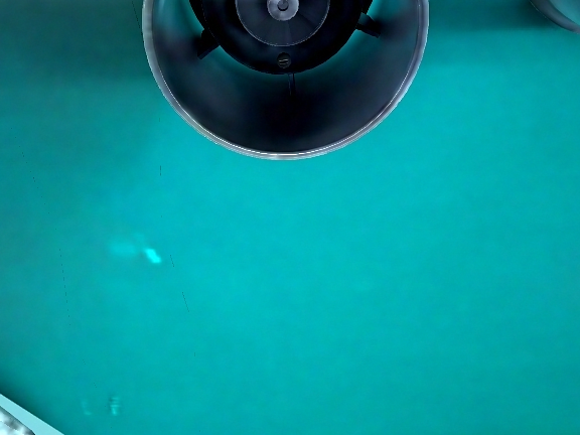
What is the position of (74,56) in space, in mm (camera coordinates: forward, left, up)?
(171, 59, 44)

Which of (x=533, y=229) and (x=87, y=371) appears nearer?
(x=533, y=229)

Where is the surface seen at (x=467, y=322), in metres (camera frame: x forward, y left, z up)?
(0.230, -0.064, -0.038)

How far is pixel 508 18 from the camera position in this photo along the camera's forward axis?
0.17 meters

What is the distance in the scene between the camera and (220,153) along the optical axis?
0.620ft

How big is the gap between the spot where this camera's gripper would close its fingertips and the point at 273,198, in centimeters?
13.1

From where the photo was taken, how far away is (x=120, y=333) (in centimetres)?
23.0

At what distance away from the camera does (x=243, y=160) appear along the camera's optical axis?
0.19 meters

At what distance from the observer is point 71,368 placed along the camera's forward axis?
9.42 inches

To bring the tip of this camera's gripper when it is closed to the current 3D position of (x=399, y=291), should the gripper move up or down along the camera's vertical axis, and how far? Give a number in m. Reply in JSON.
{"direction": "down", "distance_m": 0.033}

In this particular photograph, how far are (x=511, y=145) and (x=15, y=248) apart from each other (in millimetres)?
160

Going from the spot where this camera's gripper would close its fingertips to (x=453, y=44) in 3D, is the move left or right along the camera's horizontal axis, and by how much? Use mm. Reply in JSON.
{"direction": "right", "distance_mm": 46}

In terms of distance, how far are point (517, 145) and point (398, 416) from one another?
0.409ft

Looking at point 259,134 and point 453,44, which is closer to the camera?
point 259,134

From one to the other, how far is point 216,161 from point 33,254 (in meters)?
0.07

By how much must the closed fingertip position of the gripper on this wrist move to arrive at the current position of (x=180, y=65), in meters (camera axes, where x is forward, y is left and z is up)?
(0.065, 0.021, 0.025)

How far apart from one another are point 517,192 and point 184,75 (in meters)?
0.12

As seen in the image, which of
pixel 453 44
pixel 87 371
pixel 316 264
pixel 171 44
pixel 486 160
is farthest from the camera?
pixel 87 371

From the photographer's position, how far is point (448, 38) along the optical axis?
0.563ft

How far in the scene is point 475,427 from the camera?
0.864 ft

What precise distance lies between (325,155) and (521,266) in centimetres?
8.0

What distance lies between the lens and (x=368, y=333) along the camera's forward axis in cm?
23.2

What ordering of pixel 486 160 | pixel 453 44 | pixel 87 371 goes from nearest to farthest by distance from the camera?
pixel 453 44 → pixel 486 160 → pixel 87 371

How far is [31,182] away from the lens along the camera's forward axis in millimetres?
193

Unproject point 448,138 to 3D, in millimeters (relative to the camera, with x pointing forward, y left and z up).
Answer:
(188, -46, 23)
